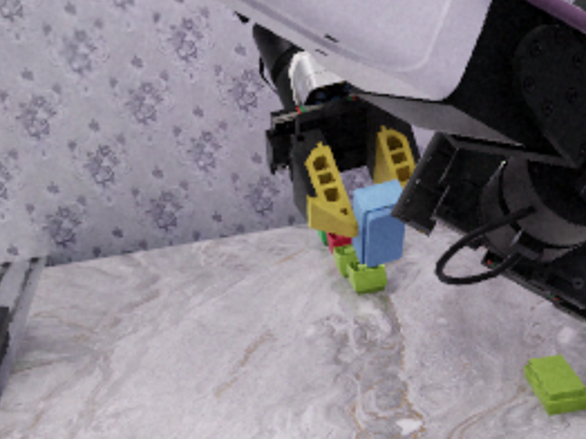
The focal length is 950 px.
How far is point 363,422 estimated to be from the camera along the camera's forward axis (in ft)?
2.217

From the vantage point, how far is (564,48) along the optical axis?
35.2 cm

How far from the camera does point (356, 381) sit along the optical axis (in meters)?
0.738

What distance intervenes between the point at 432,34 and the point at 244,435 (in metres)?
0.426

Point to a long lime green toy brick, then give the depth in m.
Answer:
(560, 399), 0.638 m

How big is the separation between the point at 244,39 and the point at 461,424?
62.7 centimetres

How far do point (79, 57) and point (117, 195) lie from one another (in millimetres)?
162

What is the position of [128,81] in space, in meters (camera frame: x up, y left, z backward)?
(0.155, 0.181, -1.138)

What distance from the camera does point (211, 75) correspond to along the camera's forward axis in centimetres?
114.7

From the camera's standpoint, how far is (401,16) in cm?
32.5

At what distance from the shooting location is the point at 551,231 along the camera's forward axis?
16.51 inches

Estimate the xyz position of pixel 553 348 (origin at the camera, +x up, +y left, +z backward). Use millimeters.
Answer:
(-103, -207, -738)

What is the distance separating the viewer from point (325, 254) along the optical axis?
104.2 centimetres

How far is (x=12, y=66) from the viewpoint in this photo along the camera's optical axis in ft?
3.668
